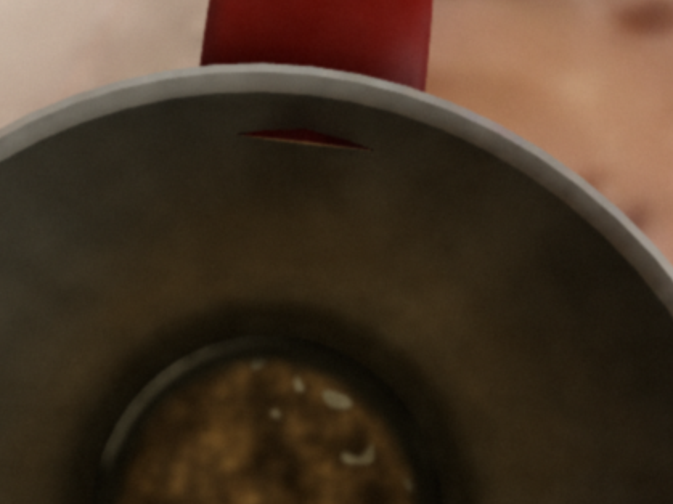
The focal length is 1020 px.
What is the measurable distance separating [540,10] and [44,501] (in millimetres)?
150

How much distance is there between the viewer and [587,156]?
0.666ft

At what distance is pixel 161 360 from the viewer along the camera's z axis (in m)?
0.12

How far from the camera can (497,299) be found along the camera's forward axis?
0.279 ft

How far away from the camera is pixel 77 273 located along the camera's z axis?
87 mm

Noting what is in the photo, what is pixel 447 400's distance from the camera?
0.369 ft

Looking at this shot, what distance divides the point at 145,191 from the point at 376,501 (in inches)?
2.05

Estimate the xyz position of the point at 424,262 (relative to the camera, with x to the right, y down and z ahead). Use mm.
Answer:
(7, 1, 89)

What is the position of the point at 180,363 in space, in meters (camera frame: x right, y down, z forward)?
(-0.018, 0.013, 0.117)

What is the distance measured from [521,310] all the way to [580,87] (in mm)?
136

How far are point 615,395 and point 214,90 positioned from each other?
3.7 centimetres

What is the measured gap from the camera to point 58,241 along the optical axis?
7.9 cm

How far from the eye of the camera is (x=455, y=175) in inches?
2.81

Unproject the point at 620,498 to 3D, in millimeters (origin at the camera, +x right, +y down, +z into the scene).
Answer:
(21, 18, 81)

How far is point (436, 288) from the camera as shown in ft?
0.30

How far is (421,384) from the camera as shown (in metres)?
0.12

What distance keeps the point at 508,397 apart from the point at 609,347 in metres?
0.02

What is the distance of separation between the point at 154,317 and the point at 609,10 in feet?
0.47
